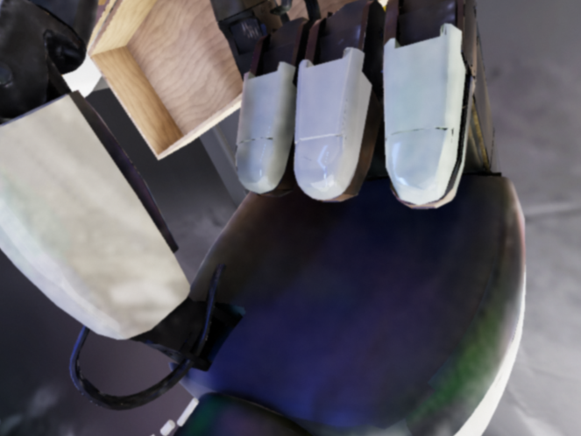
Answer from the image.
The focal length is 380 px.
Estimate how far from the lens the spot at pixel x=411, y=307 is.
Roughly 81 mm

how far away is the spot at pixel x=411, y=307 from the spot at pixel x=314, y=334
Roughly 22 mm

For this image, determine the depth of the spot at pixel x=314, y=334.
Roughly 88 mm

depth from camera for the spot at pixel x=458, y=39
Roughly 72 mm

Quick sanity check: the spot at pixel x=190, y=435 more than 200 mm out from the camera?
No

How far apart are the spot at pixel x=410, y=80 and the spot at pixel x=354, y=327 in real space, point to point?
Roughly 51 mm

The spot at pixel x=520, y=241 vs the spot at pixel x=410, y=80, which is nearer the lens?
The spot at pixel x=410, y=80

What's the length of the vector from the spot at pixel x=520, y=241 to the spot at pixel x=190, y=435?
Roughly 89 mm

